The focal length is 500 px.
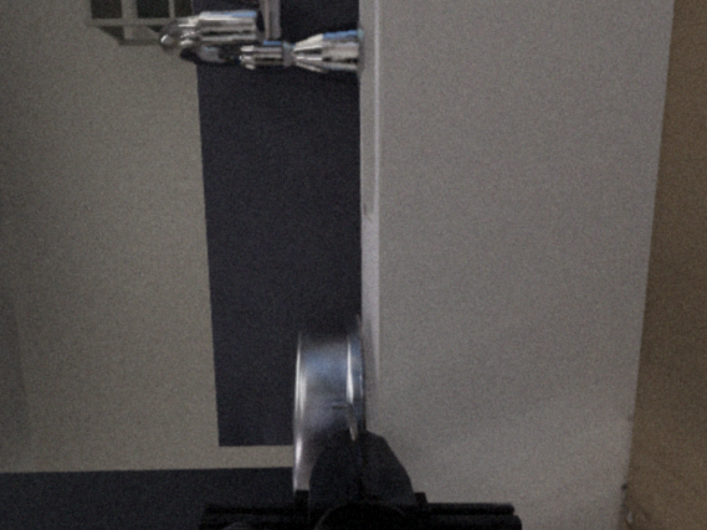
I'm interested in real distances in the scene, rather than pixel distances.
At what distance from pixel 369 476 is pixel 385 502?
19mm

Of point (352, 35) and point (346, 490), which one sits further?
point (352, 35)

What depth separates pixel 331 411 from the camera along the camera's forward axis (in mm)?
215

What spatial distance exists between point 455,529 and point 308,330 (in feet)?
0.37

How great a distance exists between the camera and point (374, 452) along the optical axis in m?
0.18

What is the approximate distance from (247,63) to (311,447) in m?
0.21

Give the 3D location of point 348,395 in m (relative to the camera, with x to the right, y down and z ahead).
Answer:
(-0.002, 0.057, 0.217)

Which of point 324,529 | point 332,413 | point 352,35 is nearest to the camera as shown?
point 324,529

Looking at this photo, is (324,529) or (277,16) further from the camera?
(277,16)

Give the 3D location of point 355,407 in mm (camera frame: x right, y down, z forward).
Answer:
(1, 61, 213)

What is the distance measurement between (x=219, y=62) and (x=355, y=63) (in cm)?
7.7

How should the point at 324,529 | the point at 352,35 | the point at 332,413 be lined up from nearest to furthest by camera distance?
the point at 324,529, the point at 332,413, the point at 352,35

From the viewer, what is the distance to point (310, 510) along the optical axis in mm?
150

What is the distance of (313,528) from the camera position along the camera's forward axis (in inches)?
5.91

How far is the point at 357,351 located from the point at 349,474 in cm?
6.6

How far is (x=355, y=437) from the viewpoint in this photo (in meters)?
0.19

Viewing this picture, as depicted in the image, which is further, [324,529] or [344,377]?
[344,377]

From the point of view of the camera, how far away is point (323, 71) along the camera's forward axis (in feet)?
0.91

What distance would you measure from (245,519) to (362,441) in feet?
0.18

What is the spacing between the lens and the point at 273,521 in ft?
0.51

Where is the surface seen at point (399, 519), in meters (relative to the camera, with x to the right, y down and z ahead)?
(0.013, 0.074, 0.146)

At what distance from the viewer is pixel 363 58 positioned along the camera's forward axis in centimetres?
27.2

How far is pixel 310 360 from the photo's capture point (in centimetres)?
22.6
